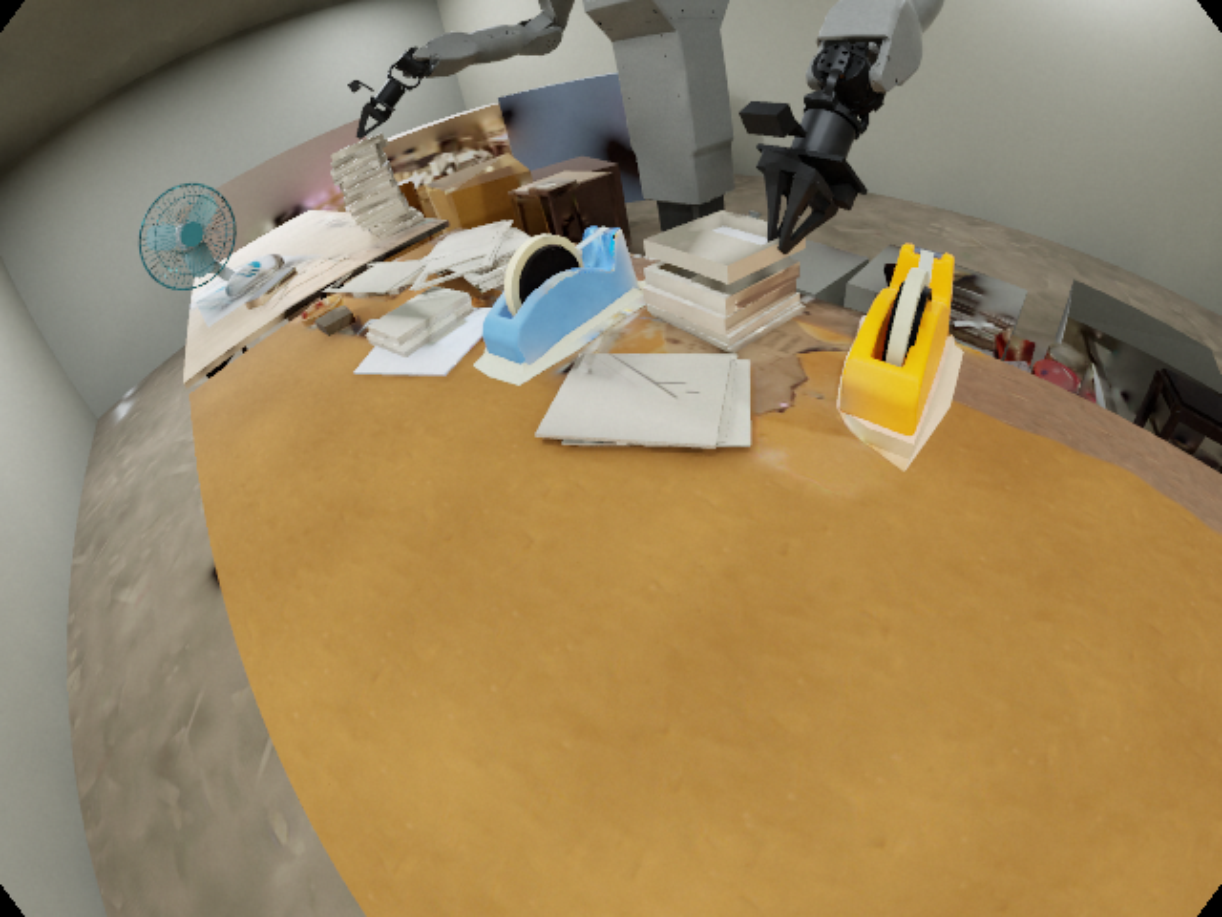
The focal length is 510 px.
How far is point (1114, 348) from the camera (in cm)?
122.1
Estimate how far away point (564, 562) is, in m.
0.34
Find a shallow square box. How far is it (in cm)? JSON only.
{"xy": [720, 241], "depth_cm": 46.9}
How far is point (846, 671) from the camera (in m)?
0.25
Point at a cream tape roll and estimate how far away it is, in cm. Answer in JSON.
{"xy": [531, 264], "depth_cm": 49.3}
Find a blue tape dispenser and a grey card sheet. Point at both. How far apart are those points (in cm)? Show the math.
Blue tape dispenser: pixel (547, 333), depth ≈ 51.9 cm
Grey card sheet: pixel (695, 392), depth ≈ 42.9 cm
Gap across the image ≈ 15.7 cm
Depth gap = 51.9 - 42.9 = 9.0 cm
Total distance = √(gap across the image² + depth gap²) = √(15.7² + 9.0²) = 18.1 cm
